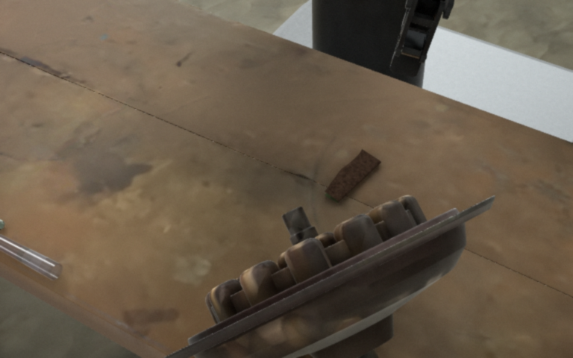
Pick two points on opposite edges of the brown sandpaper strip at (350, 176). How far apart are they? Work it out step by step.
Actual span ≈ 2.0 cm
Edges: (342, 167), (358, 184)
Span in pixels = √((358 − 342)² + (184 − 167)²) = 23 px
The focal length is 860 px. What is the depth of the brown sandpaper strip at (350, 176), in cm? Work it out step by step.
Distance from the camera = focal length × actual span / span in pixels = 860 × 2.0 / 23 = 74.8 cm
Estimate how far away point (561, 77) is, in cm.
117.6
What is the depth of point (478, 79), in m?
1.179
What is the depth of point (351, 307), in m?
0.435
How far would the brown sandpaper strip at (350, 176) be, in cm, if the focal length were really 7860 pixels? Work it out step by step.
Distance from the camera = focal length × actual span / span in pixels = 7860 × 2.0 / 23 = 683.5 cm
